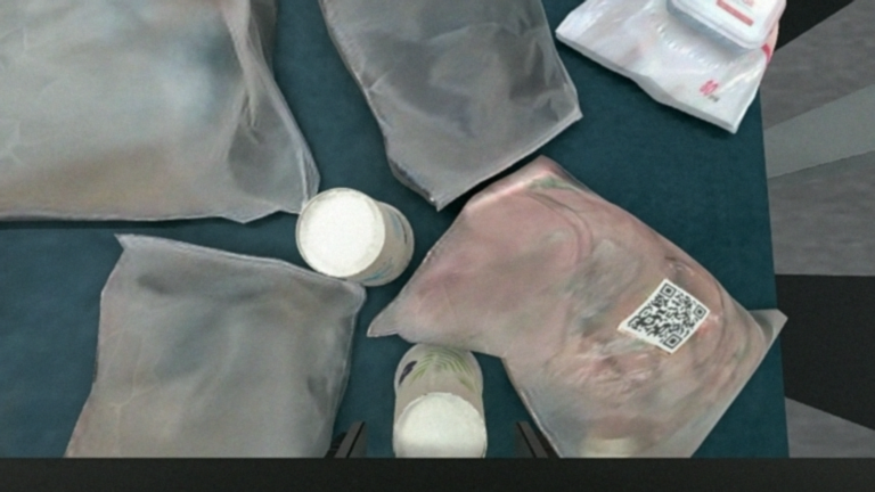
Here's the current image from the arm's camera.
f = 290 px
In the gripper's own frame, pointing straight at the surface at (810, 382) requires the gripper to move down.
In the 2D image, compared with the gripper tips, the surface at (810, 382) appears higher.
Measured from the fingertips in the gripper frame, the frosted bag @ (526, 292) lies 6.2 cm to the right, 7.8 cm up and 3.3 cm forward.
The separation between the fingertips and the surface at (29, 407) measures 34.9 cm.
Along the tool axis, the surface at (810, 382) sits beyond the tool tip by 14.3 cm.
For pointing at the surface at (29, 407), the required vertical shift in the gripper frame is down.
